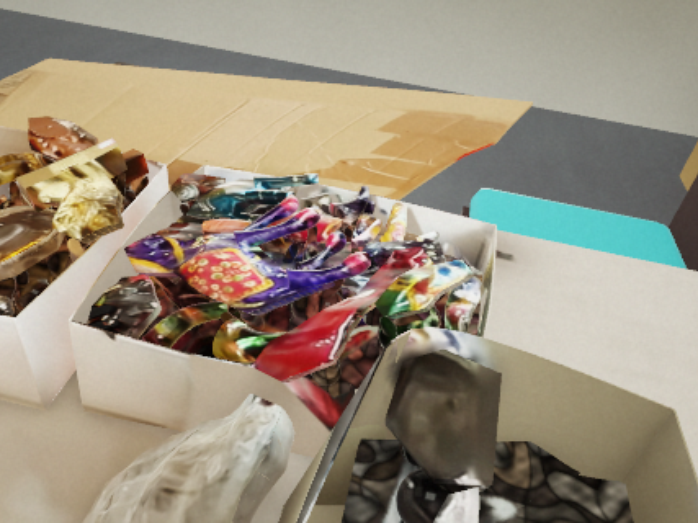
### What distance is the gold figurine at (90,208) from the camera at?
43.3 cm, roughly.

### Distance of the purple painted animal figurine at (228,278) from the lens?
The purple painted animal figurine at (228,278) sits about 39.7 cm away.

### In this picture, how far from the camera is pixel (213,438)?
37.1 cm or so.

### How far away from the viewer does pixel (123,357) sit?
Roughly 39.6 cm.

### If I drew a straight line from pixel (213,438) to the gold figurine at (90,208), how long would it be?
19.8 cm or so.

